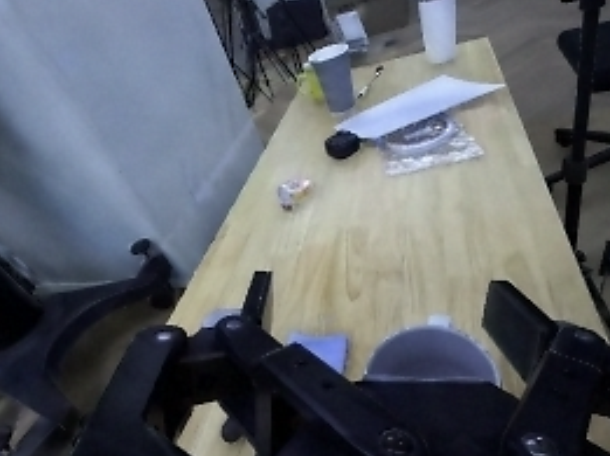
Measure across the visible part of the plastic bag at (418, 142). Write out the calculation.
Real size ≈ 14.8 cm
Opposite edges: (380, 151), (464, 132)
Apparent size = √((464 - 380)² + (151 - 132)²) = 86 px
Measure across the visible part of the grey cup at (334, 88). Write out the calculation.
Real size ≈ 15.8 cm
Opposite edges: (327, 47), (339, 116)
Apparent size = √((339 - 327)² + (116 - 47)²) = 70 px
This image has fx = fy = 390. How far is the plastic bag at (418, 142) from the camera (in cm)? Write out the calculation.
Distance = focal length · real size / apparent size = 390 · 14.8 / 86 = 67.1 cm
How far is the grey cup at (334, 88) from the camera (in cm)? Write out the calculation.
Distance = focal length · real size / apparent size = 390 · 15.8 / 70 = 88.0 cm
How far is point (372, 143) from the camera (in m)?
0.776
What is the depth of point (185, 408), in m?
0.112
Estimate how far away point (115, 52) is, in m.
1.386
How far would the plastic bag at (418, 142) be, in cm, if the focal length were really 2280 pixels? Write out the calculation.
Distance = focal length · real size / apparent size = 2280 · 14.8 / 86 = 392.4 cm
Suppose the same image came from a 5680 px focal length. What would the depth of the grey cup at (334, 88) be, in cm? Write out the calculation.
Distance = focal length · real size / apparent size = 5680 · 15.8 / 70 = 1282.1 cm
